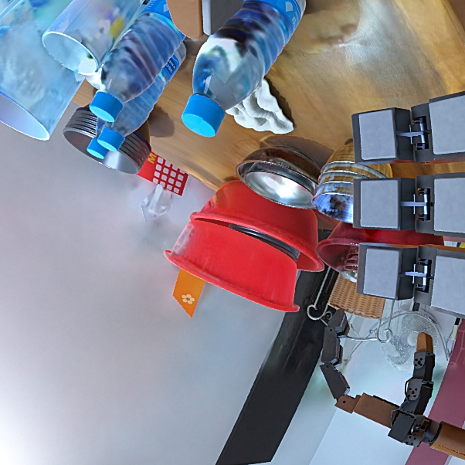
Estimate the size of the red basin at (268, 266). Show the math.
Actual size ≈ 32.0 cm
Opposite edges: (178, 237), (294, 287)
Size in pixels = sqrt((294 - 178)^2 + (287 - 237)^2) = 126 px
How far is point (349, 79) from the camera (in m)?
0.354
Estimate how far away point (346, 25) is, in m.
0.278
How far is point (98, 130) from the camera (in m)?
0.425
